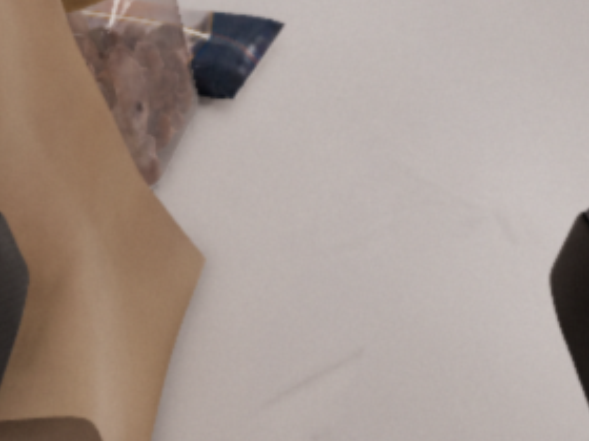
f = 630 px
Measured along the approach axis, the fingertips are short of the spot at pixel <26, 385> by 6 millimeters.
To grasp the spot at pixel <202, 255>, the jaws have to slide left.
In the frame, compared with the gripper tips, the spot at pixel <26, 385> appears lower.
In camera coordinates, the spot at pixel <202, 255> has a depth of 366 millimeters.
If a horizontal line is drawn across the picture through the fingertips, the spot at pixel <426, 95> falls above it.
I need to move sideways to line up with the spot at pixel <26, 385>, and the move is 71 millimeters left.
